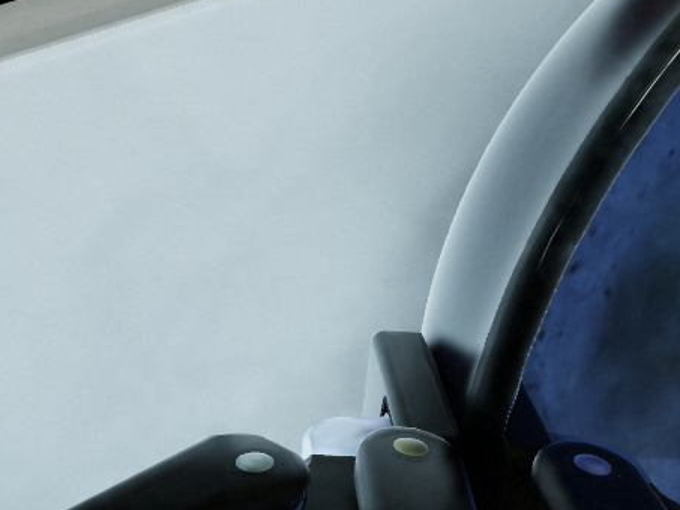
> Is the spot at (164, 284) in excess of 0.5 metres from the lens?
no
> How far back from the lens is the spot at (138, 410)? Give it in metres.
0.21 metres
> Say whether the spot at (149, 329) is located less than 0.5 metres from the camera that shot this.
yes
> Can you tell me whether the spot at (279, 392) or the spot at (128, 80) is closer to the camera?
the spot at (128, 80)
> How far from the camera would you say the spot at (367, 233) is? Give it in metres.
0.21 metres
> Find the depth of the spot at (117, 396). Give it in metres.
0.20 metres
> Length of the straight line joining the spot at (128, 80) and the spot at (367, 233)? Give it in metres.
0.05 metres
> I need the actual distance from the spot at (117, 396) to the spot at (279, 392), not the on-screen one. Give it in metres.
0.03 metres
